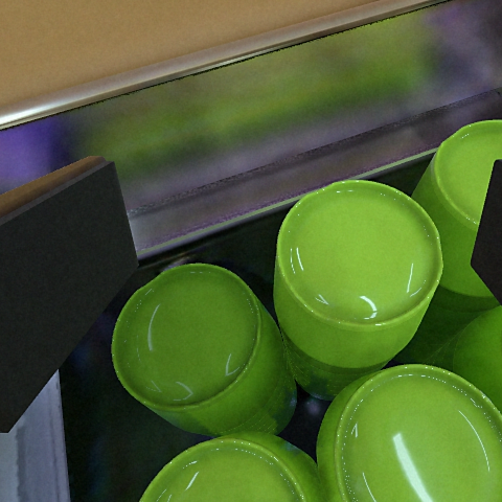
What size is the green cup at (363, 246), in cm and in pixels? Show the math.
Real size ≈ 11.9 cm
Endpoints: (313, 357), (390, 187)
Size in pixels = √((390 - 313)² + (357 - 187)²) = 187 px
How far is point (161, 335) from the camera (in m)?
0.232
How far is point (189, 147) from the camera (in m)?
0.241
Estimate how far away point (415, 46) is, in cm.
24.0
